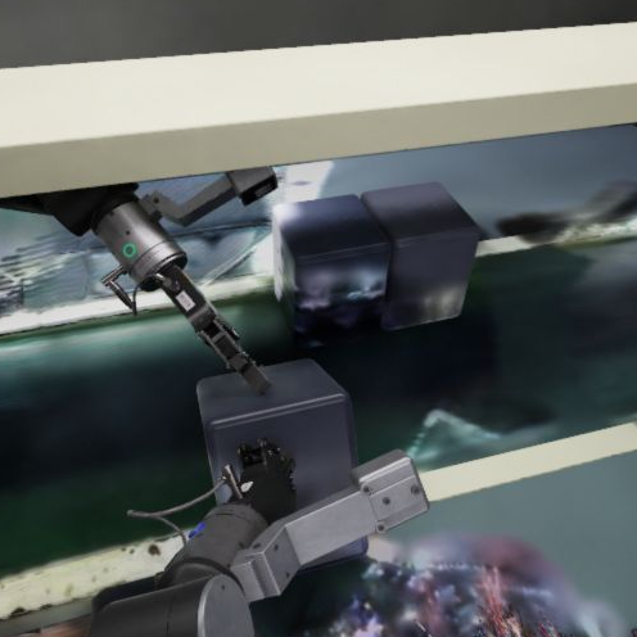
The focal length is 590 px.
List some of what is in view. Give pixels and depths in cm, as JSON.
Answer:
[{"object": "dark rounded box", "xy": [433, 230], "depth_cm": 90.3}]

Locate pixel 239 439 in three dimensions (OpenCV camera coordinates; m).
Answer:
(-0.077, 0.118, 0.573)

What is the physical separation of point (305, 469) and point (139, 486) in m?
0.298

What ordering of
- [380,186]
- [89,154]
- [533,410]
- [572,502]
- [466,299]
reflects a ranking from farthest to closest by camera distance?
[380,186], [466,299], [533,410], [572,502], [89,154]

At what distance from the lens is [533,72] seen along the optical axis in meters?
0.652

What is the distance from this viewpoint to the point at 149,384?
0.911m

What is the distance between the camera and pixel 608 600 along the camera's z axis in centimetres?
68.3

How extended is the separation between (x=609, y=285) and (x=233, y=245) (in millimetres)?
730

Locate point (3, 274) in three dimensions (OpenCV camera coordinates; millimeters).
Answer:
(-588, -83, 1098)

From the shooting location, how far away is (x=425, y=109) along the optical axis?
589mm

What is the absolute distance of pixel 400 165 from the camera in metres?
1.449

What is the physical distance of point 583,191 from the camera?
4.503 ft

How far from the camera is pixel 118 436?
0.839 metres

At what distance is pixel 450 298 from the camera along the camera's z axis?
995mm

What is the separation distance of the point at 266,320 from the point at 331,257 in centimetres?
22.2

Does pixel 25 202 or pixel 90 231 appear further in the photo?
pixel 90 231

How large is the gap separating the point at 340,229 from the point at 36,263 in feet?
2.018

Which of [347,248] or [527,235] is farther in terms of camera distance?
[527,235]
